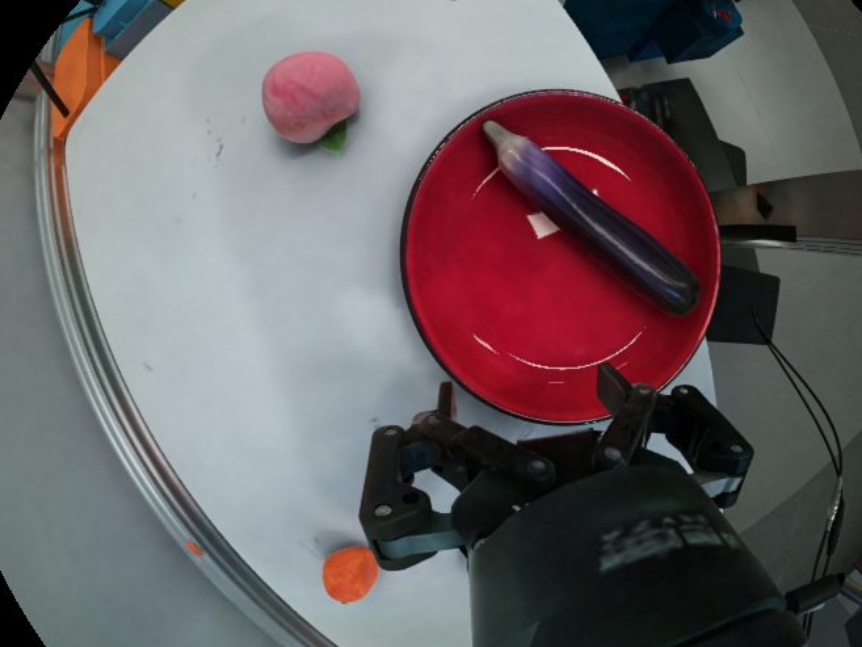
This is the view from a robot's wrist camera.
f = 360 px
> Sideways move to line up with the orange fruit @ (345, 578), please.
Estimate: 0.153 metres left.
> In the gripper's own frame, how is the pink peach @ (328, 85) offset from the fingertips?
Shift 0.124 metres left, 0.192 metres up and 0.037 metres forward.
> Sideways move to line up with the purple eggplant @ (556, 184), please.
Estimate: 0.025 metres right.
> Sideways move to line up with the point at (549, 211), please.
Estimate: 0.024 metres right.
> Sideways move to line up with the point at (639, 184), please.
Estimate: 0.106 metres right.
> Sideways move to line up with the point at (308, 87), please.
Estimate: 0.135 metres left.
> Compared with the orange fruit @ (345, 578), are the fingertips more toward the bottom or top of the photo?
The fingertips are closer to the top edge than the orange fruit @ (345, 578).
